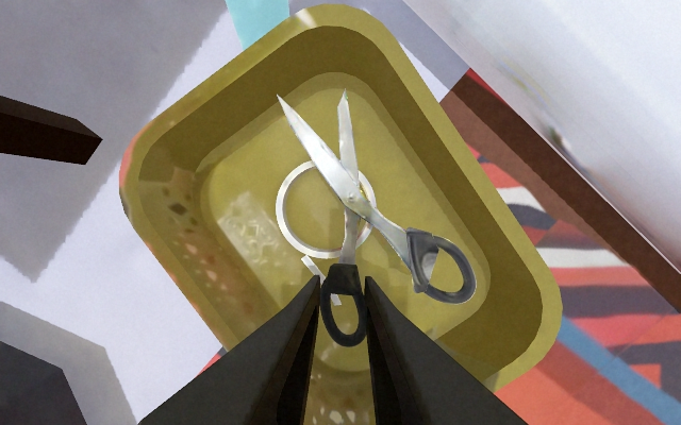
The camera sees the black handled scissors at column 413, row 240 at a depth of 0.100m.
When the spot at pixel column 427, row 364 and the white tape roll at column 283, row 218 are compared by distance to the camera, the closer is the spot at pixel column 427, row 364.
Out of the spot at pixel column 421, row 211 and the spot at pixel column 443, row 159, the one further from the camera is the spot at pixel column 421, row 211.
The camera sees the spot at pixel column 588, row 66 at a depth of 0.100m.
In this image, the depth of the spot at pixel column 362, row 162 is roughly 0.167m.
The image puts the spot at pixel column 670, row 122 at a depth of 0.097m.
